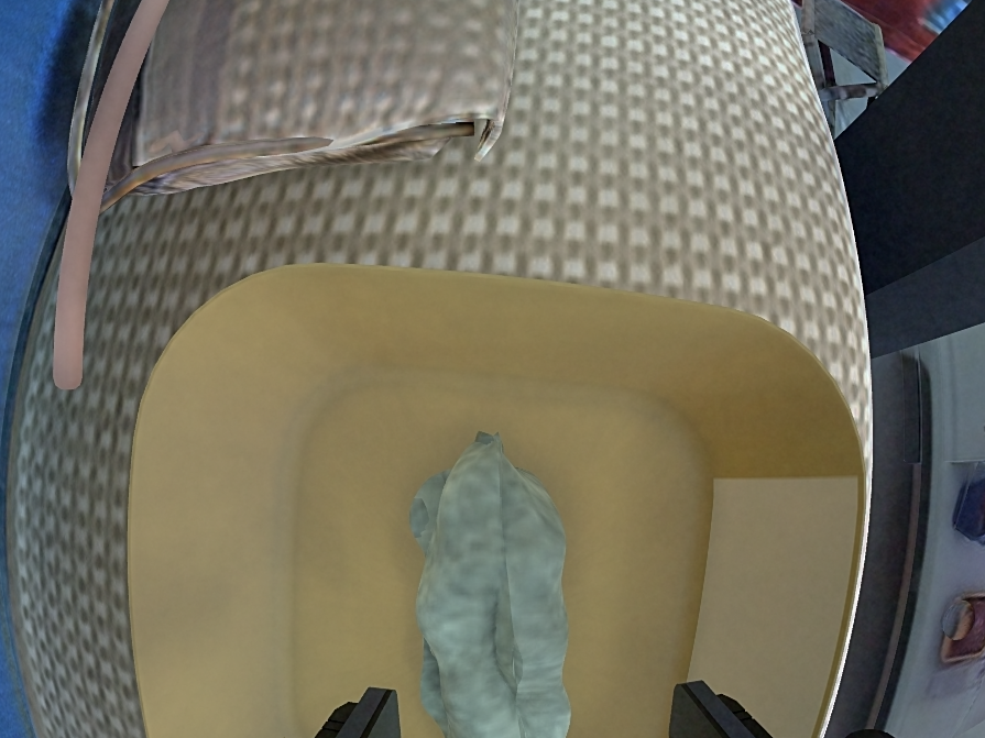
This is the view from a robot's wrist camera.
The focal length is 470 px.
What's the left-right and up-down distance between where the gripper is pointing and the pale green cloth at (x=482, y=568)?
a: left: 2cm / down: 4cm
b: left: 2cm / up: 4cm
b
Between the point at (x=658, y=153) and the point at (x=778, y=595), which sits closer to the tool tip?
a: the point at (x=778, y=595)
b: the point at (x=658, y=153)
a
Based on this wrist cam shot, is the point at (x=83, y=617) left of where the TCP is now?
a: No
b: Yes
b
In the approach direction, what's the distance between the fingertips and the pale green cloth at (x=482, y=568)?
2cm
